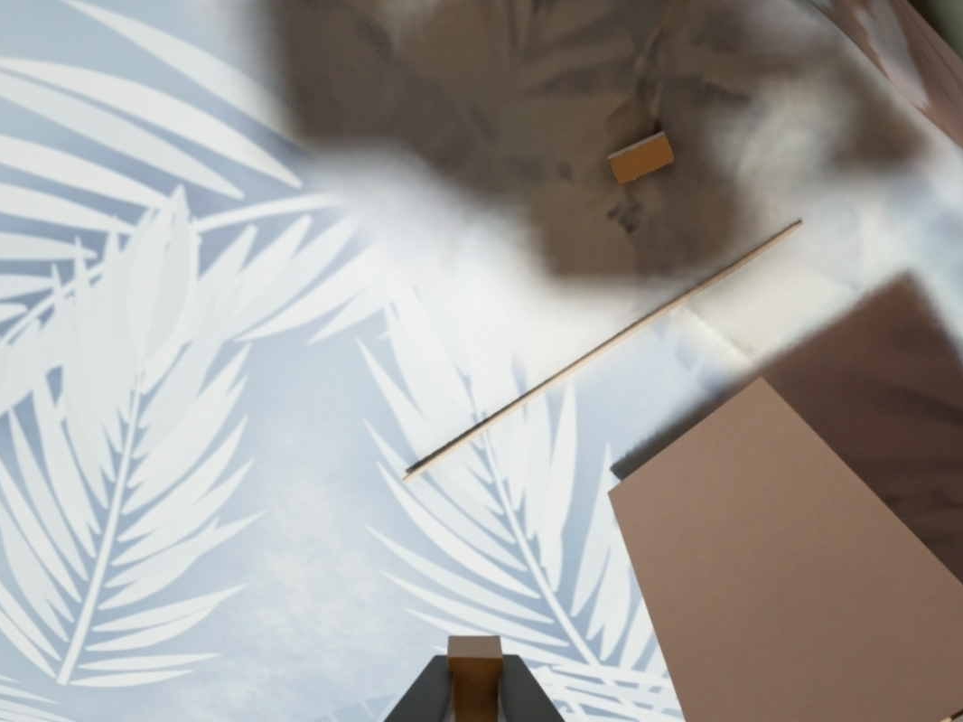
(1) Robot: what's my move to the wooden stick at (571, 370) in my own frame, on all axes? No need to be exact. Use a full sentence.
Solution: Relative to the gripper's fingertips, the wooden stick at (571, 370) is positioned 4 cm to the right, 0 cm up and 15 cm forward.
